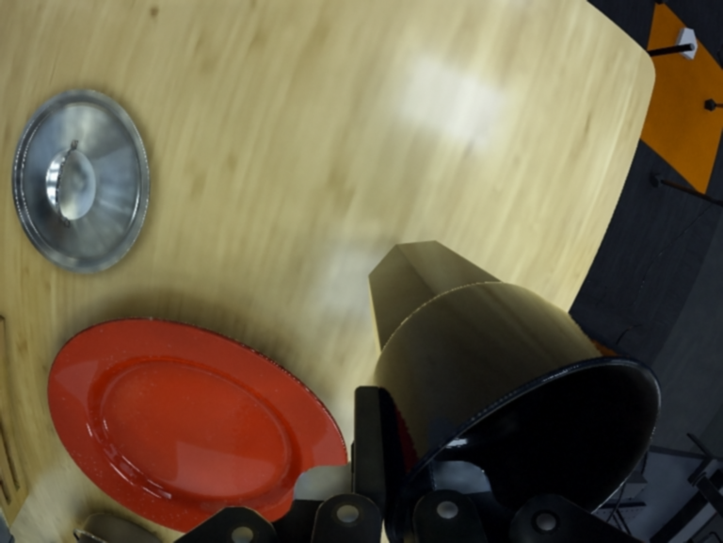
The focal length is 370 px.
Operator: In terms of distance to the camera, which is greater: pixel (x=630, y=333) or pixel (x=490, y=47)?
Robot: pixel (x=630, y=333)
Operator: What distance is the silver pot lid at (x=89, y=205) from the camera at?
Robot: 18.6 cm
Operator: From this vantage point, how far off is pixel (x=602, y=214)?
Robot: 23.6 cm
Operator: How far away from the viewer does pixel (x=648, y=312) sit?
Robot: 126.4 cm
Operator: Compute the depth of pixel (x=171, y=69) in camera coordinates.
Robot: 17.4 cm
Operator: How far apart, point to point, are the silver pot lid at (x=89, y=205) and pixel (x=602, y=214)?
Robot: 35.4 cm
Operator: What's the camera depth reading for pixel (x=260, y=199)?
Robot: 20.8 cm
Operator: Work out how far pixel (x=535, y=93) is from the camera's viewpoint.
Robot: 20.1 cm
